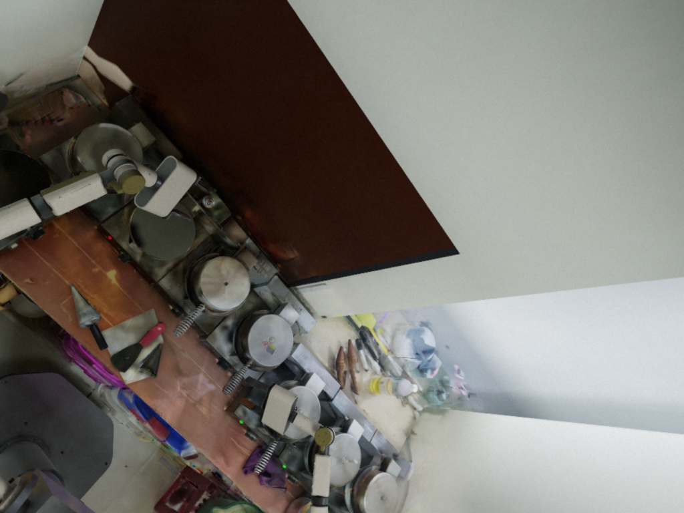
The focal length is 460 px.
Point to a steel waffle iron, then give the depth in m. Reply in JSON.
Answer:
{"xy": [270, 322], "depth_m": 1.580}

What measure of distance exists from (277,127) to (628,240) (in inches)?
34.07

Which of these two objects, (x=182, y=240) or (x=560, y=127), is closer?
(x=560, y=127)

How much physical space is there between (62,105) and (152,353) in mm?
885

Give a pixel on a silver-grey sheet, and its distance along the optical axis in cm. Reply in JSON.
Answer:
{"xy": [137, 324], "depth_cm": 156.3}

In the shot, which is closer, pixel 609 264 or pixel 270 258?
pixel 609 264

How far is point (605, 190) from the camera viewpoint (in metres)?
0.872

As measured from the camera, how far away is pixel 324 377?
175.9 cm

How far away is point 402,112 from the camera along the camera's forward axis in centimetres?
99.8

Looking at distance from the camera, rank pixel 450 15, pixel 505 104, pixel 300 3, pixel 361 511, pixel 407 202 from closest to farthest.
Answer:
pixel 450 15
pixel 505 104
pixel 300 3
pixel 407 202
pixel 361 511

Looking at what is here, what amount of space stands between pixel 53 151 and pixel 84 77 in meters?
0.344

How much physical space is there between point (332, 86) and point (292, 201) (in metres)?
0.446

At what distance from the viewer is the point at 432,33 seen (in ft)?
2.786

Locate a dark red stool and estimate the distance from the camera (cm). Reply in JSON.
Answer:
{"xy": [198, 498], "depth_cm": 222.8}

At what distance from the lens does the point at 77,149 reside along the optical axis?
4.260 ft

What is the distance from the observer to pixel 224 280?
59.16 inches

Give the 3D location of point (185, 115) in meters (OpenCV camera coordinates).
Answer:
(-0.482, -0.435, 1.414)

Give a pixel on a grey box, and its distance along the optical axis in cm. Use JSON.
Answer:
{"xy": [392, 367], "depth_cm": 204.0}

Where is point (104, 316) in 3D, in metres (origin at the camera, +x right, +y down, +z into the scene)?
(-0.778, 0.196, 1.507)

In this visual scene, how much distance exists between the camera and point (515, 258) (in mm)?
1100

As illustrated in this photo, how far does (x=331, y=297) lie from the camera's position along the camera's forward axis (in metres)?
1.685
